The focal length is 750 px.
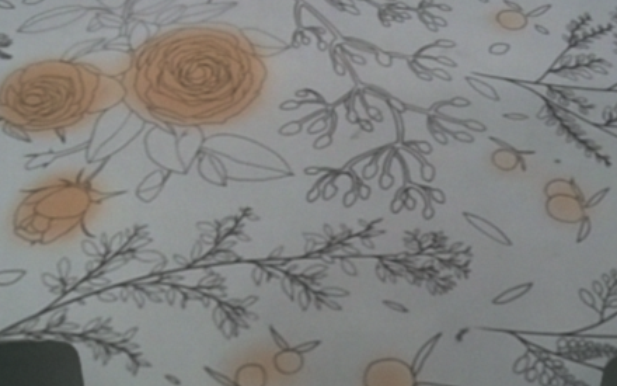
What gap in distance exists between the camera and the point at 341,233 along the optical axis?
186 millimetres

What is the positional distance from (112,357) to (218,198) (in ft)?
0.157

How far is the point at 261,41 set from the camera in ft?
0.736

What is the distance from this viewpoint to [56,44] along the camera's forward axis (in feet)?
0.731

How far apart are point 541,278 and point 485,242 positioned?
0.053ft

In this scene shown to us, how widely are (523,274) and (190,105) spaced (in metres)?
0.100

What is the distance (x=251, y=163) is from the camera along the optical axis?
19.8 centimetres

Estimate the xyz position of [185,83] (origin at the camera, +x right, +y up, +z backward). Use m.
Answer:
(-0.035, 0.031, -0.214)

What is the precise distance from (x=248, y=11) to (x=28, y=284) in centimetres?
10.5

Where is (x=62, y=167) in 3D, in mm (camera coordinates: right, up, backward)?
(-64, 6, -197)

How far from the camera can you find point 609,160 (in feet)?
0.655

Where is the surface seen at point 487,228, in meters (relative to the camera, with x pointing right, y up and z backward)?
(0.045, -0.009, -0.187)

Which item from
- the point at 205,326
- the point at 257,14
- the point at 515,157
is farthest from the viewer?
the point at 257,14

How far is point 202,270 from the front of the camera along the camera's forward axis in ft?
0.589

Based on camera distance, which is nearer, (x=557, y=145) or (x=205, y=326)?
(x=205, y=326)

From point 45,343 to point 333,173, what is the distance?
0.107 m

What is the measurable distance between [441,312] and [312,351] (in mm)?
32

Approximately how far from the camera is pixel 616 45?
0.739ft

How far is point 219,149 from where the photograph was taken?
20.1cm

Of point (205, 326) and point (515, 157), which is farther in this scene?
point (515, 157)

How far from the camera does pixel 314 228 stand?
0.187 metres

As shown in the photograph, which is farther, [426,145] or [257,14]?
[257,14]

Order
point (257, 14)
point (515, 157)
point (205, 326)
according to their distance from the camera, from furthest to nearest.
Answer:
point (257, 14)
point (515, 157)
point (205, 326)
